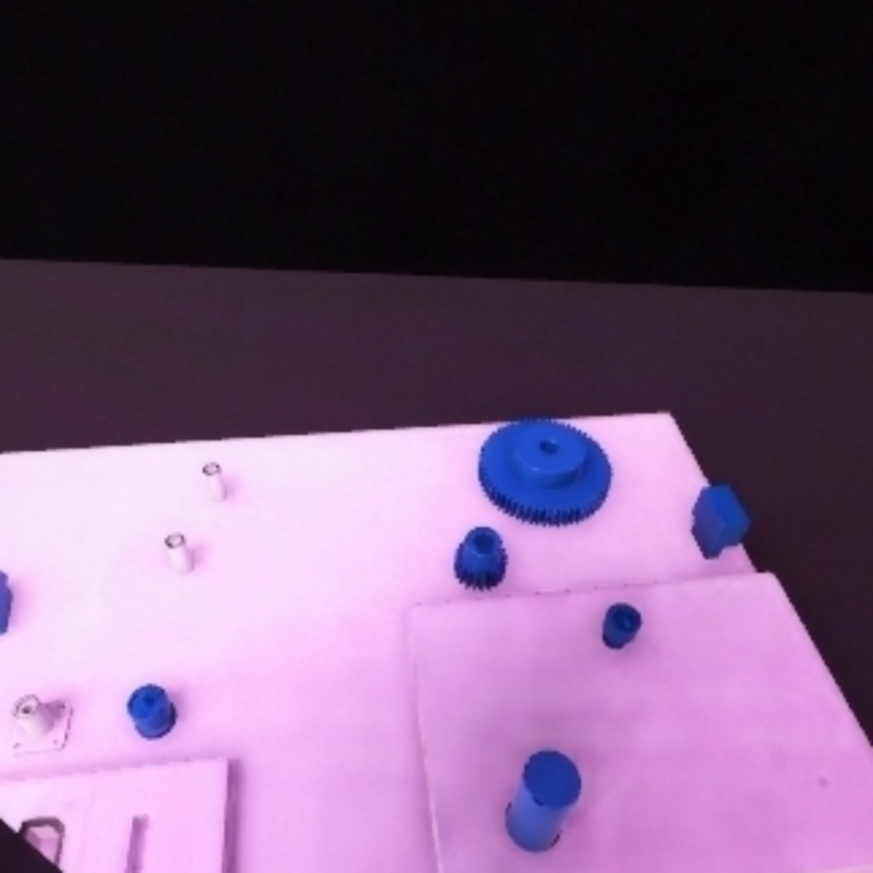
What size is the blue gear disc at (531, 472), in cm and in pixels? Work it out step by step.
Real size ~ 6.2 cm
Edges: (478, 472), (612, 472)
Size in the image = 612 - 478 = 134 px
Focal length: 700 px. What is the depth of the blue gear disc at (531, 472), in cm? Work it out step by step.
Depth = focal length * real size / size in the image = 700 * 6.2 / 134 = 32.4 cm
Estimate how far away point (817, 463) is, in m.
0.36
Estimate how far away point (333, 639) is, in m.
0.27
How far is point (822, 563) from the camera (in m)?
0.32
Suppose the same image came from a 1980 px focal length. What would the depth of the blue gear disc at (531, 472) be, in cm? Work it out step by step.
Depth = focal length * real size / size in the image = 1980 * 6.2 / 134 = 91.6 cm
